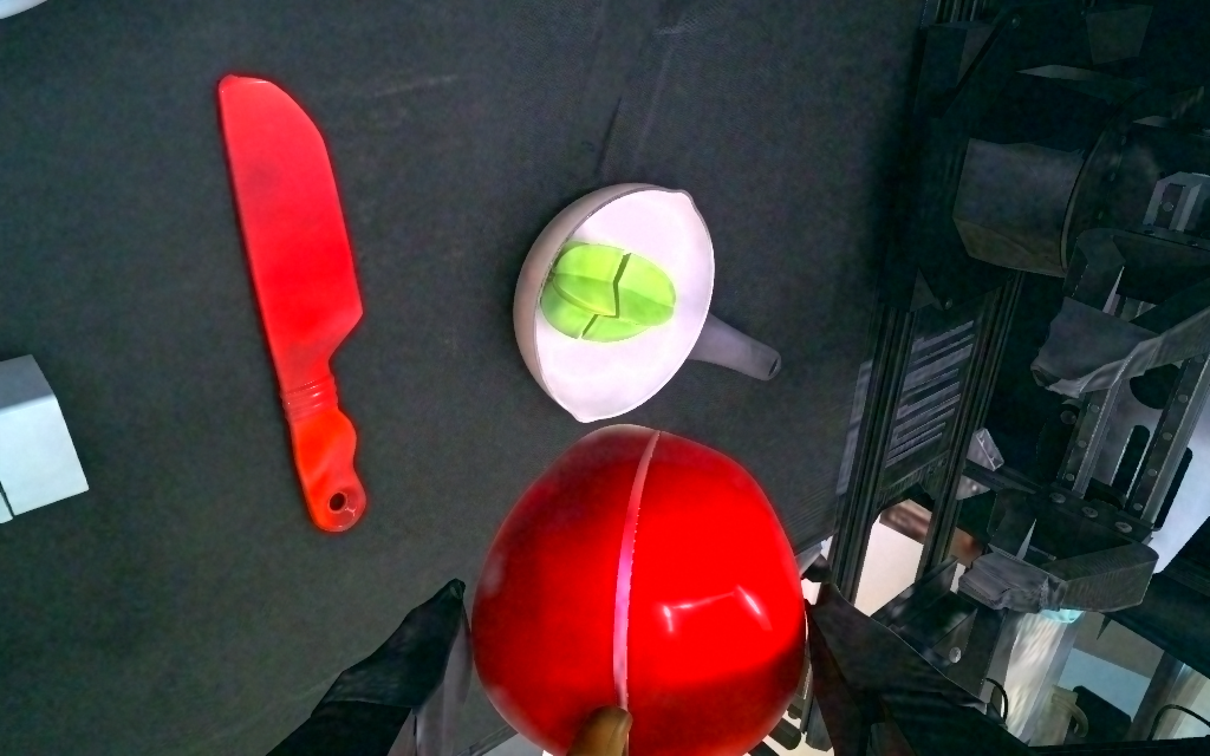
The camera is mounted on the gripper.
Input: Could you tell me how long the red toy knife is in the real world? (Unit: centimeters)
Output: Approximately 19.4 centimeters
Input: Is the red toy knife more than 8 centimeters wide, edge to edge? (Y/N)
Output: N
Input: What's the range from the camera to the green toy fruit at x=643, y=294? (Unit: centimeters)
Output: Approximately 41.8 centimeters
